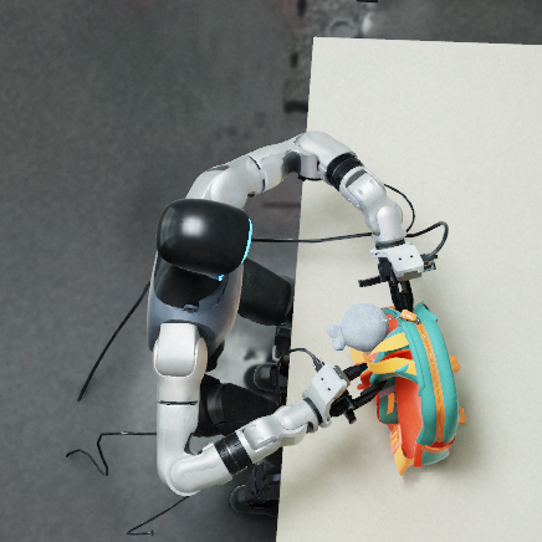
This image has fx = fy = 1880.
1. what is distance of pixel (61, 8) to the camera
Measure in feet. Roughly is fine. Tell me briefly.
Measured from the camera, pixel (61, 8) is 14 feet away.
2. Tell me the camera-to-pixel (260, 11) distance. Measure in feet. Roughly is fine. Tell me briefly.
Pixel (260, 11) sits 14 feet from the camera.
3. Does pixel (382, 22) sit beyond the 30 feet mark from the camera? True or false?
false
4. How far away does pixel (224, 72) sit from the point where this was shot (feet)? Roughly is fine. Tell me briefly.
Pixel (224, 72) has a depth from the camera of 14 feet.
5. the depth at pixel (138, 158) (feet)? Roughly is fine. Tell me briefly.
The distance between the lens and pixel (138, 158) is 14 feet.
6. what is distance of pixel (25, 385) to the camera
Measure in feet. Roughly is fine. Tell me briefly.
The z-distance from the camera to pixel (25, 385) is 13 feet.
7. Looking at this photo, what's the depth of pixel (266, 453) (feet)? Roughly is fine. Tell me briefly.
Measured from the camera, pixel (266, 453) is 10 feet away.
